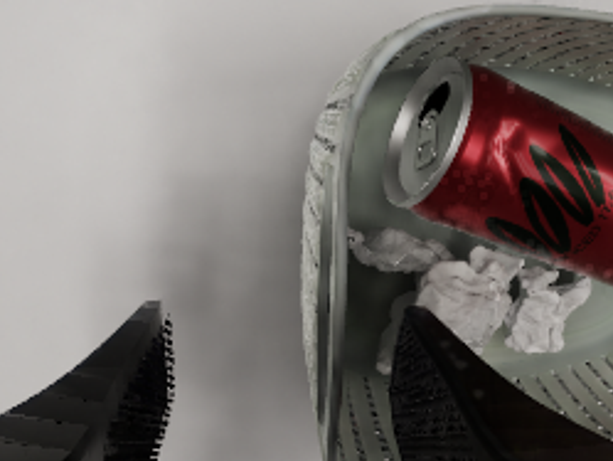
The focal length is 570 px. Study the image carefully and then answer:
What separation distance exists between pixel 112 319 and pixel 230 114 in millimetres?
92

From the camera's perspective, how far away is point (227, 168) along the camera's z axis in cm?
21.0

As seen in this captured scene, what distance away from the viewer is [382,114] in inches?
8.41

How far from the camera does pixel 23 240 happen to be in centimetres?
20.1

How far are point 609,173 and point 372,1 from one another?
4.22 inches

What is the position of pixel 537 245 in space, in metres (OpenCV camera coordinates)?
(0.080, 0.005, 0.187)

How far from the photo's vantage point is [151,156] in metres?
0.204

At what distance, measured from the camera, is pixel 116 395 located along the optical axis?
86mm

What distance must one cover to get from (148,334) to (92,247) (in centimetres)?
11.5

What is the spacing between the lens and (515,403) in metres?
0.081

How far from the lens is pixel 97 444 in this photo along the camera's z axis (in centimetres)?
6.7

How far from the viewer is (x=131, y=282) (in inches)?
8.37

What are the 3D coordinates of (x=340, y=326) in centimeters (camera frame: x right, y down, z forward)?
(0.7, 2.0, 11.8)
